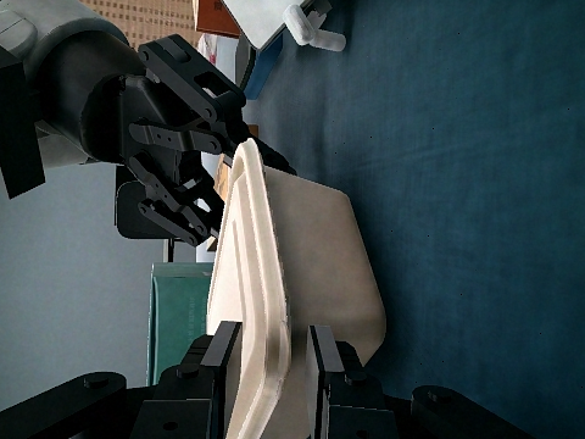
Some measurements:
Of the two, the point at (160,384) and the point at (209,284), the one nearest the camera is the point at (160,384).
Relative to the camera, the point at (148,142) sits at a depth of 28.1 centimeters.
Out of the point at (323,204) and the point at (278,383), closest to the camera is the point at (278,383).
The direct distance between the point at (104,149) and the point at (148,142) works out to 4.5 centimeters.
Measured from the camera, the farther of the point at (104,149) and the point at (265,187) is the point at (104,149).
